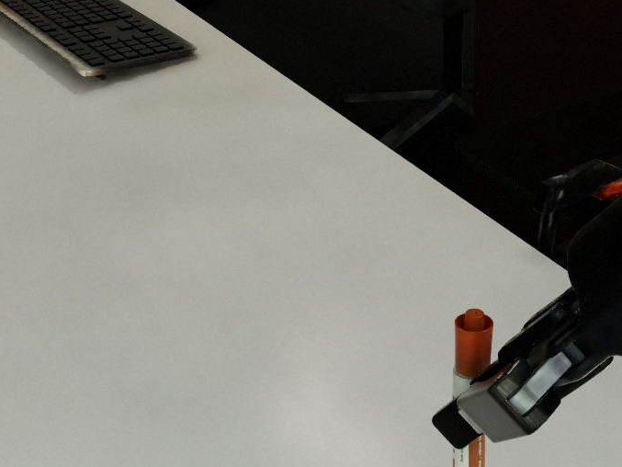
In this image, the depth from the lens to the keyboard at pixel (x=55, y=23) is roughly 1.7 metres.
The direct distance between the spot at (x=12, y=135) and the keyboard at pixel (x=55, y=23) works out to 0.3 metres.
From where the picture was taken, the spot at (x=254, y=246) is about 1.2 metres away.
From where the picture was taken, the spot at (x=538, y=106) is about 2.5 metres away.
